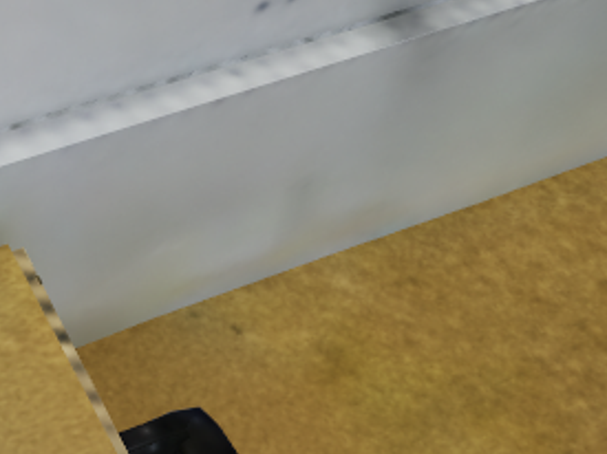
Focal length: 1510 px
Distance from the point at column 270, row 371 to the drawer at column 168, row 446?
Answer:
About 23.1 centimetres.
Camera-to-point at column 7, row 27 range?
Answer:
About 80.3 centimetres.
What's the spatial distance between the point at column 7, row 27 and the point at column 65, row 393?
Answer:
About 19.8 centimetres.
